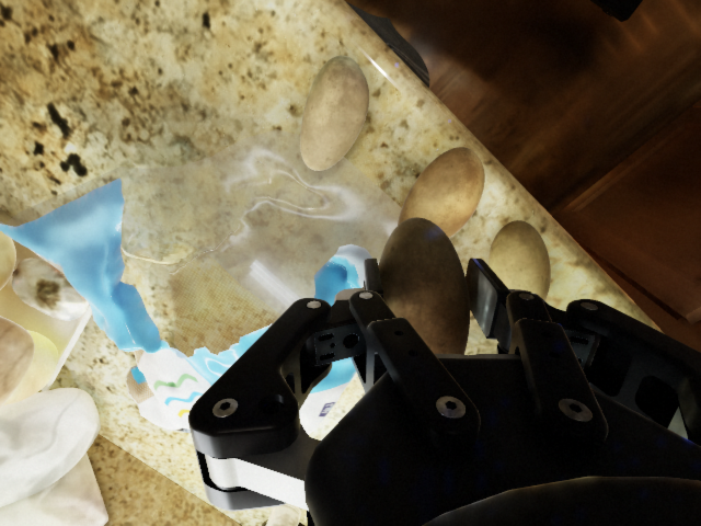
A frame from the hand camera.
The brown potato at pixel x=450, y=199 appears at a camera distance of 252 mm.
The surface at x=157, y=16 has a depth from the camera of 276 mm.
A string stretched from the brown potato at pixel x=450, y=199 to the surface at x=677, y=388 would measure 182 mm.
